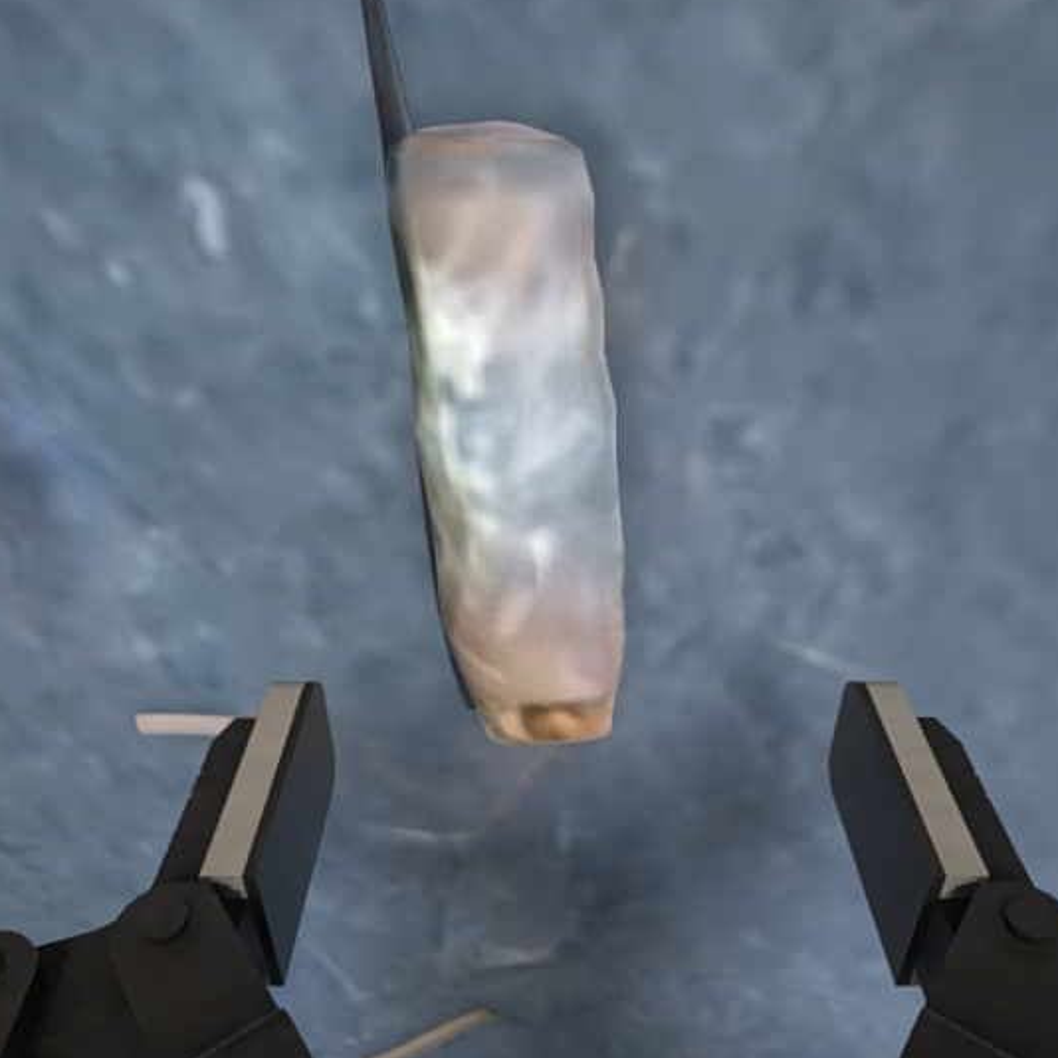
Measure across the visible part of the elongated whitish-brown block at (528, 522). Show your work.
True size ≈ 14.9 cm
Edges: (480, 123), (555, 742)
Size in pixels = √((555 − 480)² + (742 − 123)²) = 624 px
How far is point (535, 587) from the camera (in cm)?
22.3
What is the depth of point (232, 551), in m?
0.250
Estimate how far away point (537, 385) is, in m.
0.201
